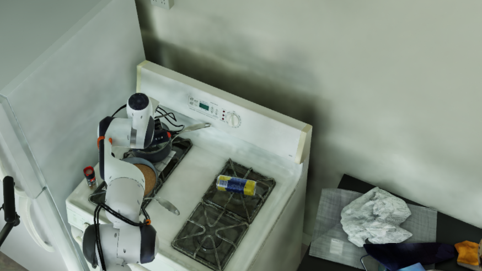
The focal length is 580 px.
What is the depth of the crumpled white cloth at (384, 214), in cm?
237.0
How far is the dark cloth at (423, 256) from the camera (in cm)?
222.0
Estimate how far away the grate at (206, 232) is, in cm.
216.0
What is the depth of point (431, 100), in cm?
198.4
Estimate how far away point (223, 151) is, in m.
2.405
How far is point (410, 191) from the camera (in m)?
2.356
